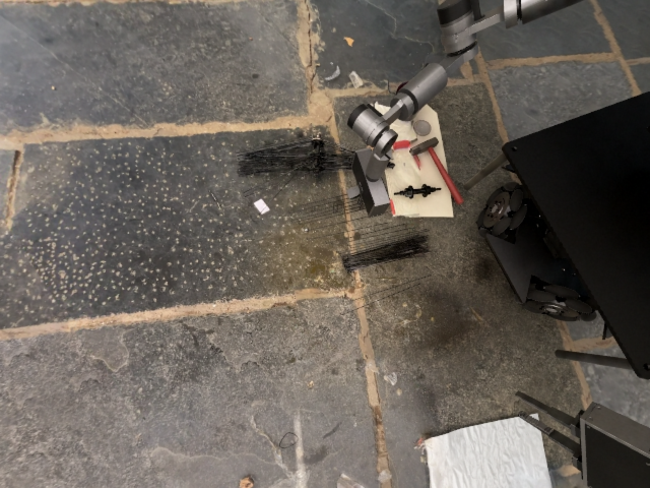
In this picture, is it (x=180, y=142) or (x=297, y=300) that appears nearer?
(x=297, y=300)

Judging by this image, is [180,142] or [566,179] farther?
[180,142]

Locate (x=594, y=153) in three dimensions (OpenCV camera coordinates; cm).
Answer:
(57.7, -19.4, 61.4)

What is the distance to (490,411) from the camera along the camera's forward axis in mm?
789

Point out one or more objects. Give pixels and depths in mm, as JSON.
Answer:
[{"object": "black spokes", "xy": [318, 170], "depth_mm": 905}, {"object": "red handled hammer", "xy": [449, 183], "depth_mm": 927}, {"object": "laced hub", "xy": [317, 141], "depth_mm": 879}]

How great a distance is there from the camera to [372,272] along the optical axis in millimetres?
862

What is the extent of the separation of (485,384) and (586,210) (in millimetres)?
519

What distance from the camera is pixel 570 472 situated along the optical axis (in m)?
0.764

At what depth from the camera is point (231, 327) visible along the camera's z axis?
0.800 meters

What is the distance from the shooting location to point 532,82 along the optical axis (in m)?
1.076

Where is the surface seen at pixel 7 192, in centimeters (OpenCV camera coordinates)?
(-94.3, -15.2, 85.4)

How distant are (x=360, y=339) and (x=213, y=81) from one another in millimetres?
975

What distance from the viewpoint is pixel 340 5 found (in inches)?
43.70

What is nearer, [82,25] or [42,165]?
[42,165]

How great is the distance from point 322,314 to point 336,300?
0.058 m

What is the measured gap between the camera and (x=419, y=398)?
786 mm

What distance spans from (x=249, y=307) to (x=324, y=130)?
2.040 feet

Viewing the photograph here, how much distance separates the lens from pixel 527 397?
54.4 cm
